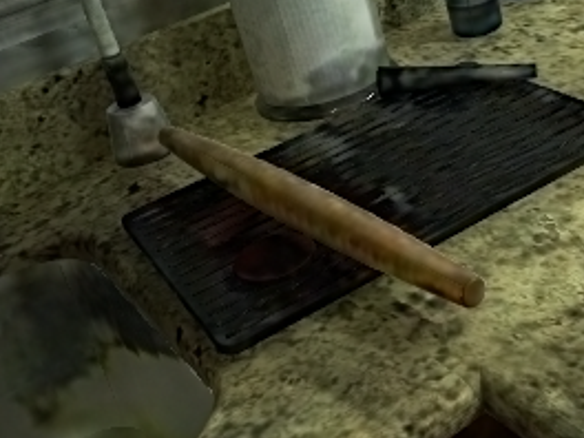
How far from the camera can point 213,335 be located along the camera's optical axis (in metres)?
0.71

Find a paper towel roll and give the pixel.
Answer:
(288, 9)

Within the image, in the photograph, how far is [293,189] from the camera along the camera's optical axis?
0.79m

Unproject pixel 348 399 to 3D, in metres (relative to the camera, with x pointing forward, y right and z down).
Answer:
(0.623, 0.038, 0.116)

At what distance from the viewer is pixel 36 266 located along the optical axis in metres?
0.98

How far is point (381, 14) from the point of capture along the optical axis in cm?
121.4

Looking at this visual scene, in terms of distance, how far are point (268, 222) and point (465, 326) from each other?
245 mm

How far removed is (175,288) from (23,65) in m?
0.39

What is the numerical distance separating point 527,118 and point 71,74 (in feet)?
1.64

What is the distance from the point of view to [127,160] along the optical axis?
1.05 meters

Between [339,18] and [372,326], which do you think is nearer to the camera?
[372,326]

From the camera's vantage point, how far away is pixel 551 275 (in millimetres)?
670

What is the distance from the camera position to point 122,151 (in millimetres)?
1051

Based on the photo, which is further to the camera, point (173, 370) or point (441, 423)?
point (173, 370)

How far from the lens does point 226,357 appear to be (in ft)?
2.31

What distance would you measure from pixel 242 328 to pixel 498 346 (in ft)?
0.63

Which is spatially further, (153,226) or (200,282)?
(153,226)

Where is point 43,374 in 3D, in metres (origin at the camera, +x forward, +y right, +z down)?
(1.024, -0.250, 0.157)
